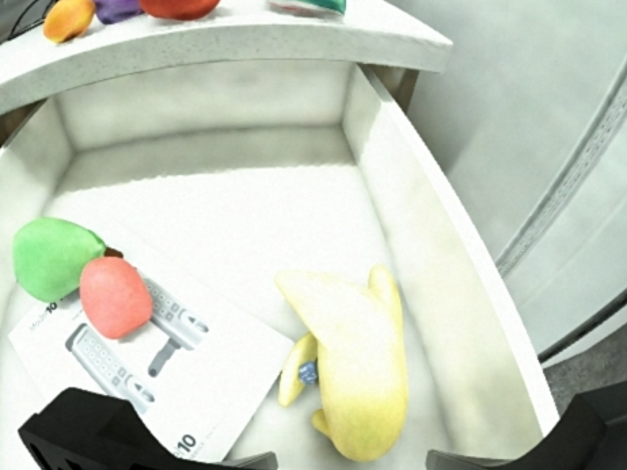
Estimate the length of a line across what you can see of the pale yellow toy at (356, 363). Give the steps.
Actual span ≈ 7.1 cm
Edge pixels: (282, 369), (405, 360)
Span in pixels = sqrt((405 - 282)^2 + (369 - 360)^2) = 123 px
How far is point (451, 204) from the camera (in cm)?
18.7
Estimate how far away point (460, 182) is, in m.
0.35
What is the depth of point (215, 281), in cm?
23.3
